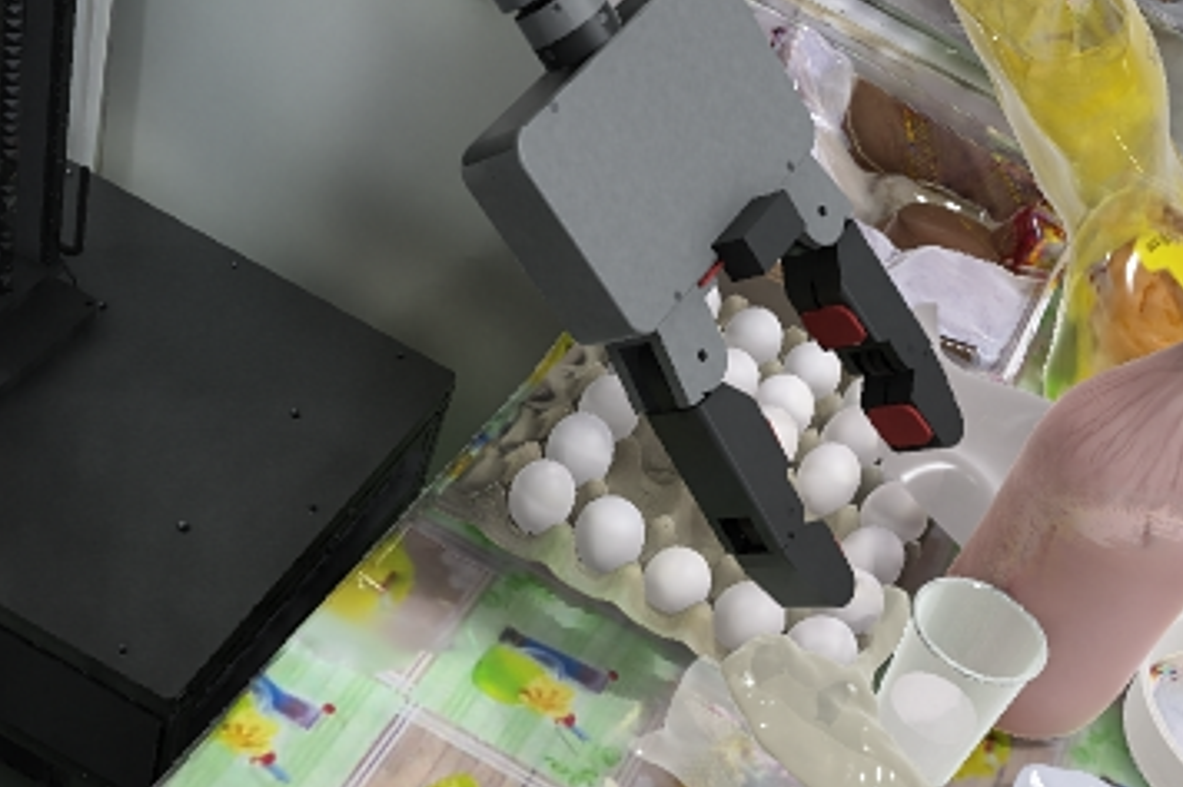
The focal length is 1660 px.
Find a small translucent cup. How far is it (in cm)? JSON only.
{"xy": [988, 649], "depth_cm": 99.7}
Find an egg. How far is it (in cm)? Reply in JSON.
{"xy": [546, 479], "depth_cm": 100.0}
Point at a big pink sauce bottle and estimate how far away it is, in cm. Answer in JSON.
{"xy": [1174, 503], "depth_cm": 89.7}
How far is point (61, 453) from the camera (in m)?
1.483
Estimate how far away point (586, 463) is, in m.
1.042
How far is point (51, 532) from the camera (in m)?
1.425
